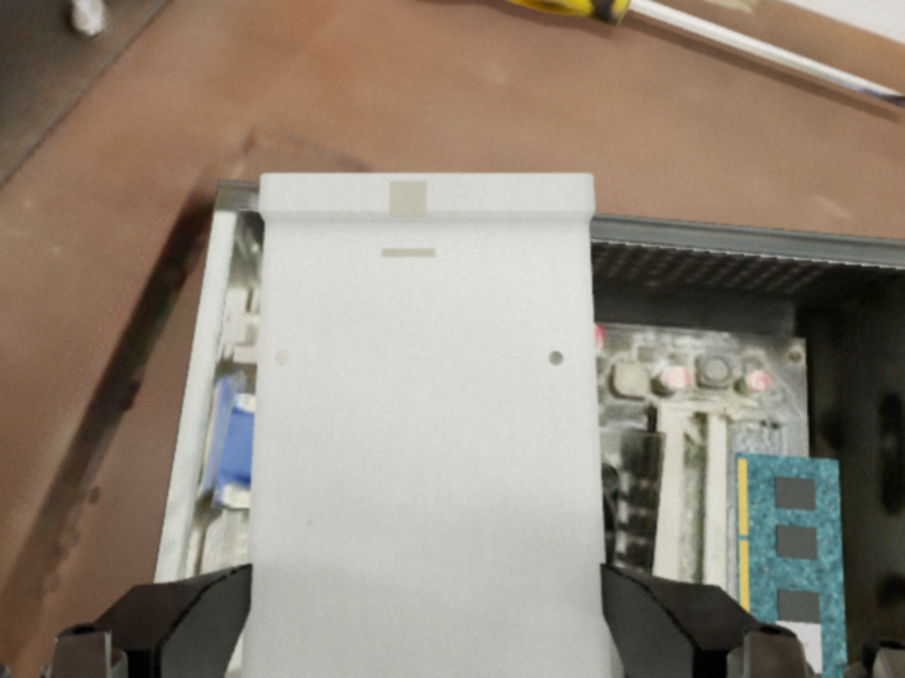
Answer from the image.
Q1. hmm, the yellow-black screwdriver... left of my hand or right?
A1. Confirmed: right.

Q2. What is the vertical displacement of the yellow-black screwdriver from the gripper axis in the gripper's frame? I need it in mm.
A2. A correction of 161 millimeters up.

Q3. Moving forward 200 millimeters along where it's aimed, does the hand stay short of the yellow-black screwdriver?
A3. no

